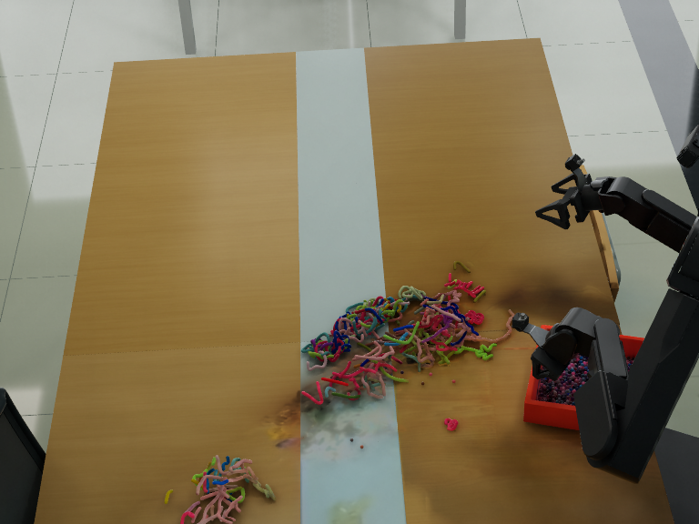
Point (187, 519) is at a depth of 2.6 meters.
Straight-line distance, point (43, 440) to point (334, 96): 1.2 meters.
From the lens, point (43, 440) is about 3.8 meters away.
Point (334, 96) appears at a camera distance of 3.7 meters.
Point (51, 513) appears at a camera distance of 2.7 meters.
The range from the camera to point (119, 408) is 2.9 meters.
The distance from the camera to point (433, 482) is 2.7 meters.
